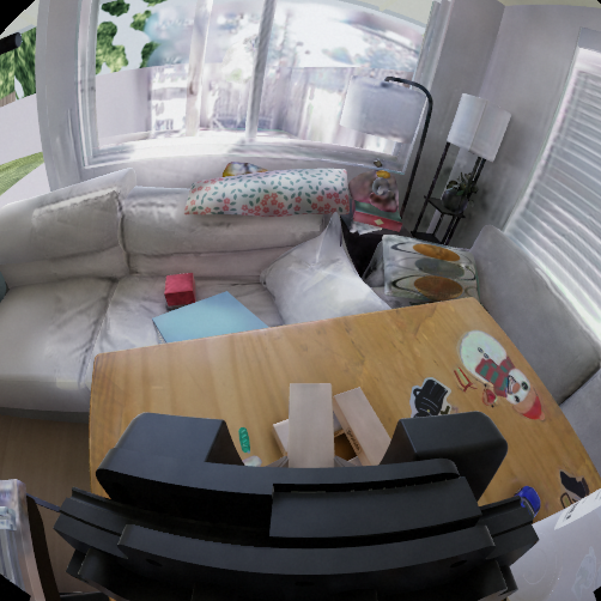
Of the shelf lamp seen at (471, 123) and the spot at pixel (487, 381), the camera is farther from the shelf lamp seen at (471, 123).
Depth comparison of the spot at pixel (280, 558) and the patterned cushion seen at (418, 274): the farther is the patterned cushion seen at (418, 274).
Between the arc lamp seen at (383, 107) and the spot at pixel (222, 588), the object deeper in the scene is the arc lamp seen at (383, 107).
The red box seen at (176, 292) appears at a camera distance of 106 cm.
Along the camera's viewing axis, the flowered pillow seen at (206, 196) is 114 cm out.
